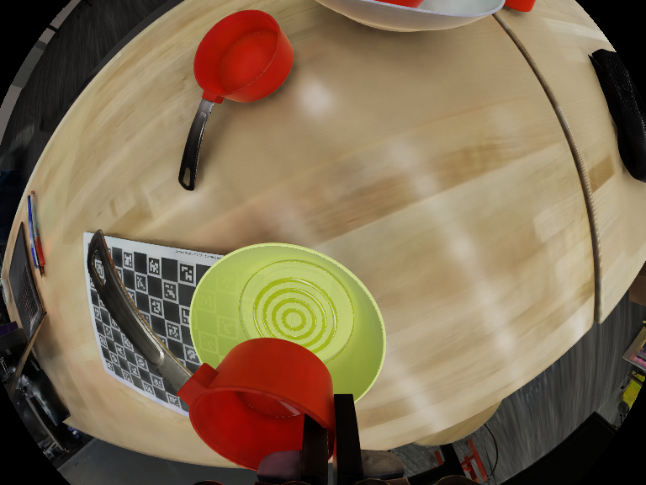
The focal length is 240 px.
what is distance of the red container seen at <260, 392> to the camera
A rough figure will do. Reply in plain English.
The red container seen at <260, 392> sits about 6 cm away.
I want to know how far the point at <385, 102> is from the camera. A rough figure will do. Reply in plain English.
It's roughly 16 cm from the lens.
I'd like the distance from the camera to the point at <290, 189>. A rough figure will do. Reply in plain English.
Its depth is about 17 cm.
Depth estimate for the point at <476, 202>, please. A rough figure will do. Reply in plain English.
Close to 16 cm.
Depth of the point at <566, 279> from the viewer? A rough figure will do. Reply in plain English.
The point at <566, 279> sits about 16 cm away.
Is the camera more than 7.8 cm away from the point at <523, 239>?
yes
